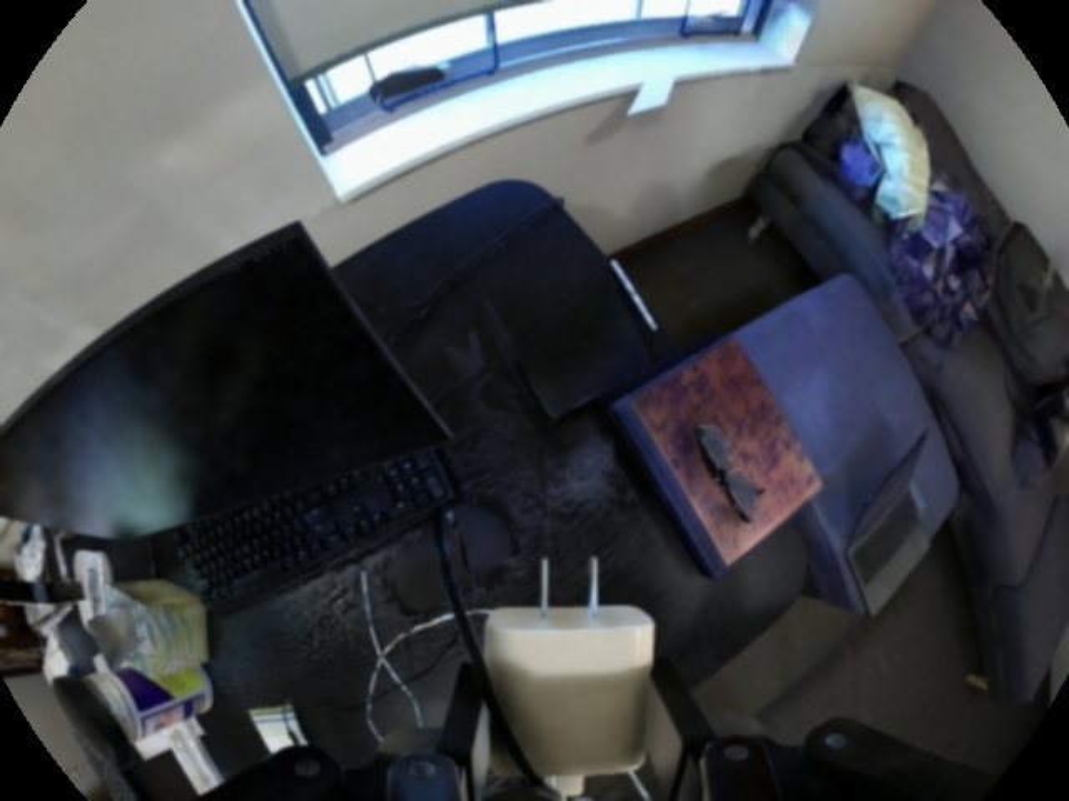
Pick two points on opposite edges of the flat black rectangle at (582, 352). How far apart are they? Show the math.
Actual size ≈ 12.5 cm
Opposite edges: (559, 310), (604, 392)
Size in the image = √((604 - 559)² + (392 - 310)²) = 94 px
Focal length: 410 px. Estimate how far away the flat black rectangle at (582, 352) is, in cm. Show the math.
Depth = focal length × actual size / size in the image = 410 × 12.5 / 94 = 54.5 cm
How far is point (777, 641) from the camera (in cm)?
104.3
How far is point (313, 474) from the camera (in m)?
0.372
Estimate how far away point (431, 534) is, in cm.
47.4
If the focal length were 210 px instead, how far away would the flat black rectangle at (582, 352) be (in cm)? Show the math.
Depth = focal length × actual size / size in the image = 210 × 12.5 / 94 = 27.9 cm
